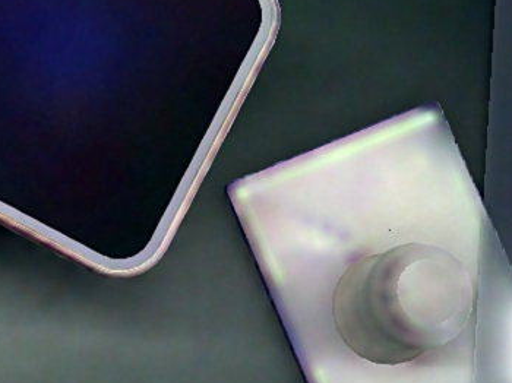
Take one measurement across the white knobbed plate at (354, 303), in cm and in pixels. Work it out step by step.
Actual span ≈ 5.3 cm
Edges: (283, 333), (479, 253)
Apparent span = √((479 - 283)² + (333 - 253)²) = 212 px
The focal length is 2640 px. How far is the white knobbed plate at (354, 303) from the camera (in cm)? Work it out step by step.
Depth = focal length × actual span / apparent span = 2640 × 5.3 / 212 = 66.0 cm
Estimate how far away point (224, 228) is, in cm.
64.9
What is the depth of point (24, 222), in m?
0.583
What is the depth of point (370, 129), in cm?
65.1
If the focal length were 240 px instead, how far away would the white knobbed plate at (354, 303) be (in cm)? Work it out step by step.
Depth = focal length × actual span / apparent span = 240 × 5.3 / 212 = 6.0 cm
